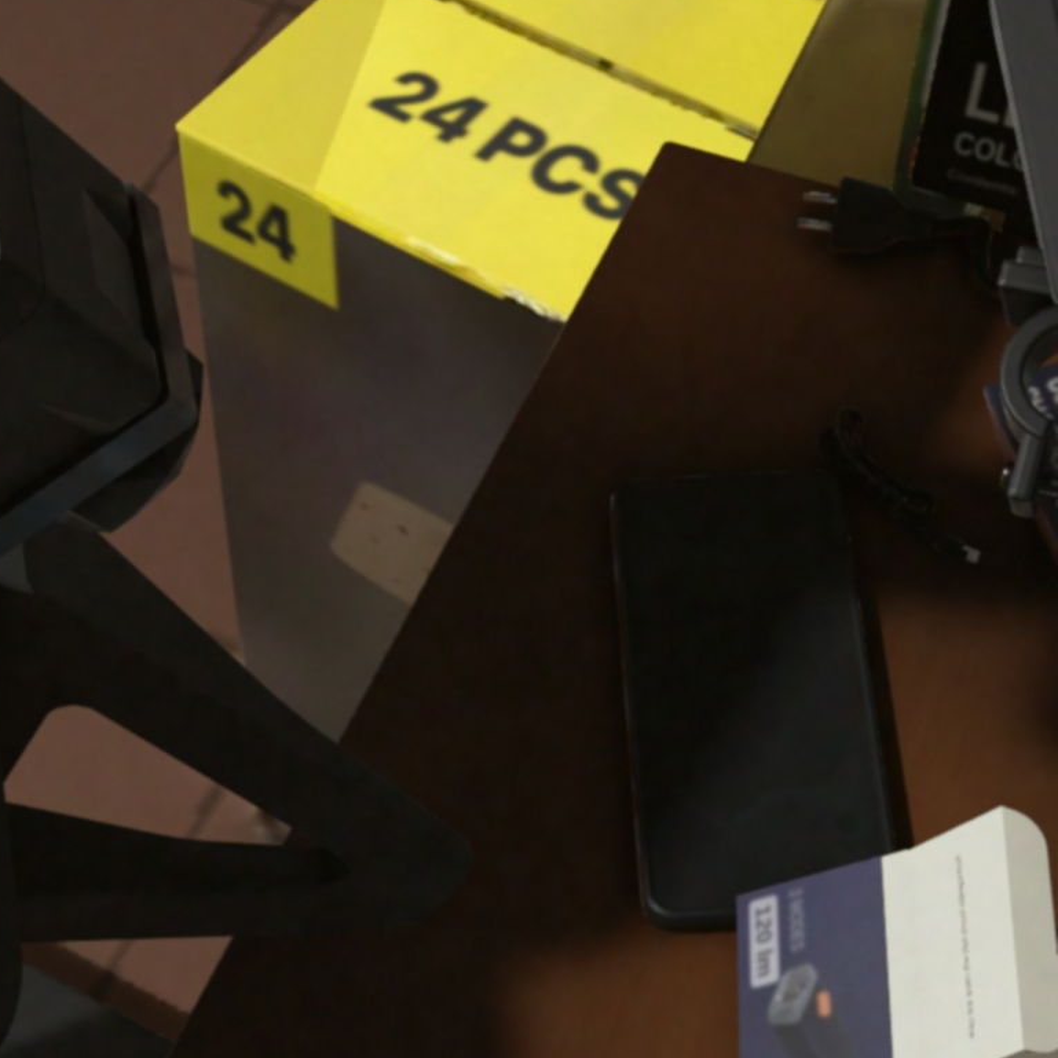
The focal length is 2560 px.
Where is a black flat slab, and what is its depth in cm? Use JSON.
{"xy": [757, 736], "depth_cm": 78.7}
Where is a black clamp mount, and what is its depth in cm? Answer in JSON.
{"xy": [1033, 453], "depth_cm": 44.3}
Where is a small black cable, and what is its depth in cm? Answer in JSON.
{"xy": [855, 458], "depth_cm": 84.6}
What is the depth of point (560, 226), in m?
1.31
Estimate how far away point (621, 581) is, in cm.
82.4
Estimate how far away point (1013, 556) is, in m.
0.84
